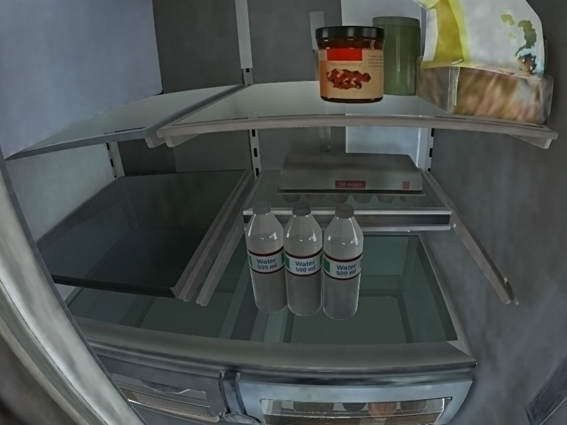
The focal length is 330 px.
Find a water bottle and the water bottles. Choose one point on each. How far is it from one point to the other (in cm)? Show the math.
Water bottle: pixel (349, 232), depth ≈ 46.4 cm
Water bottles: pixel (301, 262), depth ≈ 49.8 cm
Offset in the image plane ≈ 8.2 cm
Depth offset = 49.8 − 46.4 = 3.4 cm
Straight-line distance = √(offset in the image plane² + depth offset²) = √(8.2² + 3.4²) = 8.9 cm
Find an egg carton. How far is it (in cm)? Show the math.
Pixel: (328, 173)
Opposite edges: (279, 177), (421, 177)
Size in the image = 421 − 279 = 142 px
Physical size ≈ 23.7 cm
Depth = focal length × physical size ÷ size in the image = 330 × 23.7 ÷ 142 = 55.1 cm
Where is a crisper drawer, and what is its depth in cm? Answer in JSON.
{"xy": [397, 403], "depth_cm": 47.3}
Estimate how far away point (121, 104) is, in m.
0.519
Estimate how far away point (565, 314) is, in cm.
23.4
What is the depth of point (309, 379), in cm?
46.6
